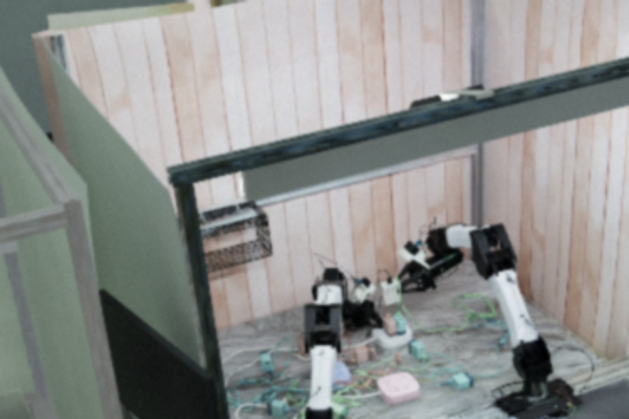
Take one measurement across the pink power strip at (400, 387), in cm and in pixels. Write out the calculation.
Physical span ≈ 10.8 cm
Opposite edges: (377, 393), (417, 383)
Apparent span = sqrt((417 - 377)^2 + (393 - 383)^2) = 41 px
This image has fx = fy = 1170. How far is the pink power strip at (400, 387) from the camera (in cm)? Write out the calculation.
Distance from the camera = focal length * physical span / apparent span = 1170 * 10.8 / 41 = 308.2 cm
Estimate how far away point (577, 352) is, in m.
3.181
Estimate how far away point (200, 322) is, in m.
2.147
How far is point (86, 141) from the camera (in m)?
2.616
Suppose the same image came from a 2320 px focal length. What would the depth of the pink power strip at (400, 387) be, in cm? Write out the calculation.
Distance from the camera = focal length * physical span / apparent span = 2320 * 10.8 / 41 = 611.1 cm
